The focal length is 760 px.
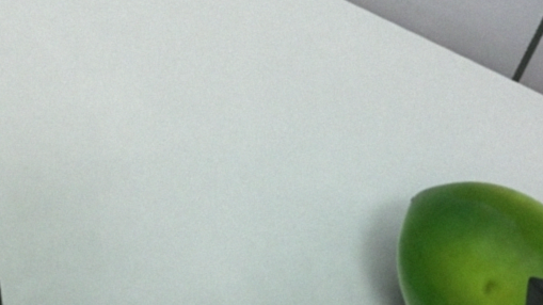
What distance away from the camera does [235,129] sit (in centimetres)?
33.9

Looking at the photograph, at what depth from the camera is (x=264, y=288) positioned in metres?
0.285

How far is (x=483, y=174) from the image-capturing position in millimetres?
342

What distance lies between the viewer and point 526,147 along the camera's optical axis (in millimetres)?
358

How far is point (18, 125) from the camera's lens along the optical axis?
12.70 inches

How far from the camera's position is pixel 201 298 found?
278 mm

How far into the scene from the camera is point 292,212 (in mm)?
311

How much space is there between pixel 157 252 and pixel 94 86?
0.309 ft

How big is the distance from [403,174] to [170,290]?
0.119 meters

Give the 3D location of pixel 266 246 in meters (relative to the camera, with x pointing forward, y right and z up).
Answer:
(0.298, -0.002, -0.037)

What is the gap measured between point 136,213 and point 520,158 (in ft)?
0.586

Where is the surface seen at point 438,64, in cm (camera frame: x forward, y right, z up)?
(39.1, 8.6, 4.5)

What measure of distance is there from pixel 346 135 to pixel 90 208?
0.119 meters

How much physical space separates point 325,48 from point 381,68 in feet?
0.098

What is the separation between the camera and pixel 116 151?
0.320 meters

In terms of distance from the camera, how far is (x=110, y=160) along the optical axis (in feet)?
1.039

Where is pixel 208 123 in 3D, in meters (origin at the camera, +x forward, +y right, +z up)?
(0.339, -0.028, 0.013)
